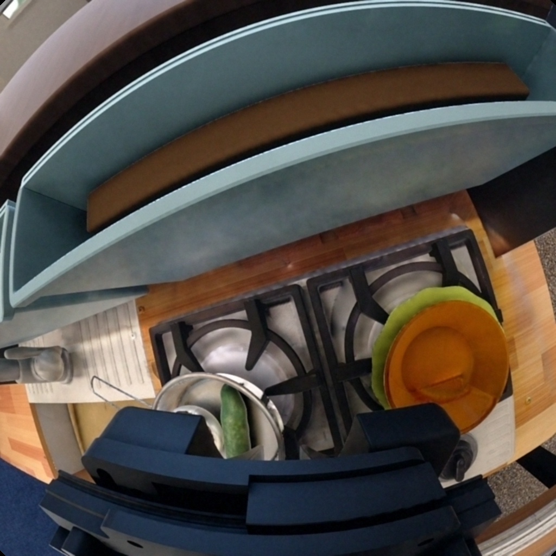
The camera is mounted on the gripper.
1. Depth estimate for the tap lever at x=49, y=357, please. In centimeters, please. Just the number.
20.6
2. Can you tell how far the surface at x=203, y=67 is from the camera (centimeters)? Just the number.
6.1
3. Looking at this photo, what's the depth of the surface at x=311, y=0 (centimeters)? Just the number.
12.8
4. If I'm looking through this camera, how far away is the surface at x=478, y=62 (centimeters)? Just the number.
6.4
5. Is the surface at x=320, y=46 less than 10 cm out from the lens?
yes
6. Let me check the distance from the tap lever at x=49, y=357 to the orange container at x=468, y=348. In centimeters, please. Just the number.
37.6
